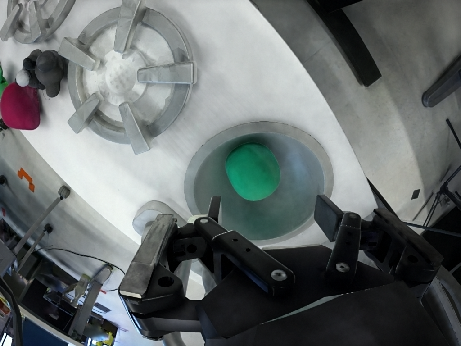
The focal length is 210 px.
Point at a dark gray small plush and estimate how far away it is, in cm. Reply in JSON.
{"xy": [47, 63], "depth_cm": 12.4}
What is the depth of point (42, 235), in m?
0.91
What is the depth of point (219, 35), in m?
0.15
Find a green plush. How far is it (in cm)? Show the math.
Pixel: (262, 179)
Edge pixels: (239, 145), (267, 197)
Span in pixels = √((267 − 239)² + (197 − 145)²) = 59 px
Physical span ≈ 6.6 cm
Depth = focal length × physical span ÷ span in pixels = 210 × 6.6 ÷ 59 = 23.5 cm
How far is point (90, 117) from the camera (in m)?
0.17
